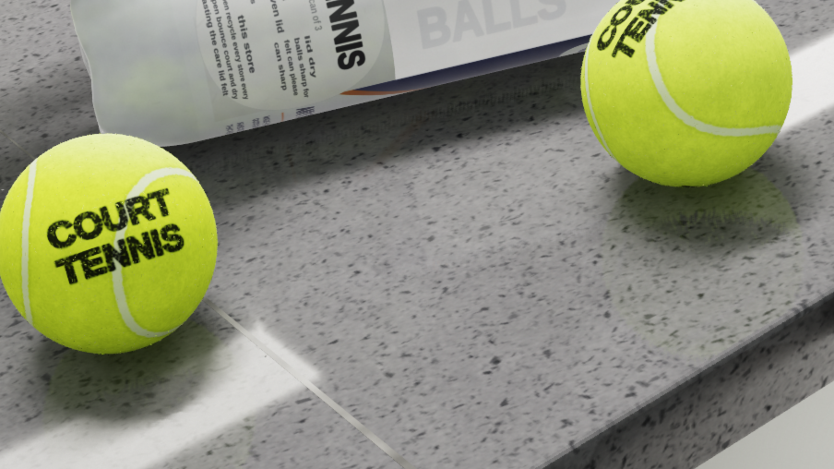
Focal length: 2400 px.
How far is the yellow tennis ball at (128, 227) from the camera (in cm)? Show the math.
Real size: about 6.6 cm
Endpoints: (16, 307), (197, 180)
Size in the image = sqrt((197 - 16)^2 + (307 - 180)^2) = 221 px
Depth = focal length * real size / size in the image = 2400 * 6.6 / 221 = 71.7 cm
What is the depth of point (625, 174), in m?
0.790
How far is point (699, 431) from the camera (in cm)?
70.3
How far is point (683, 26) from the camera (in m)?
0.739
